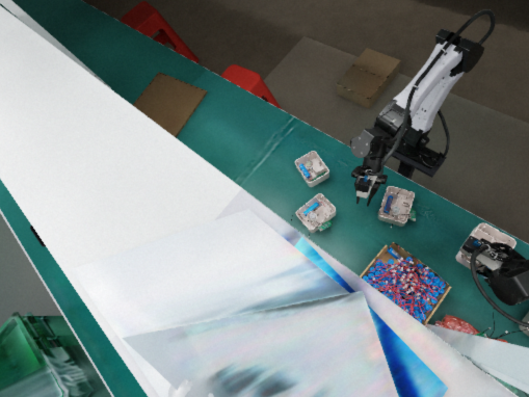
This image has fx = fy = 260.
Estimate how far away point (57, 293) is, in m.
1.13
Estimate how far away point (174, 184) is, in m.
0.62
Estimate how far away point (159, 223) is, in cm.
58.8
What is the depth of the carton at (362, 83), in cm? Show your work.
Real size ≈ 42.0 cm
Edges: (350, 99), (386, 55)
Size in pixels = √((386 − 350)² + (99 − 55)²) = 57 px
Distance from the camera = focal length × real size ÷ size in pixels = 260 × 42.0 ÷ 57 = 191.6 cm
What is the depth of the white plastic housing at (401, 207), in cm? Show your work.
Real size ≈ 12.5 cm
Edges: (381, 202), (416, 212)
Size in pixels = √((416 − 381)² + (212 − 202)²) = 36 px
Distance from the camera = focal length × real size ÷ size in pixels = 260 × 12.5 ÷ 36 = 90.3 cm
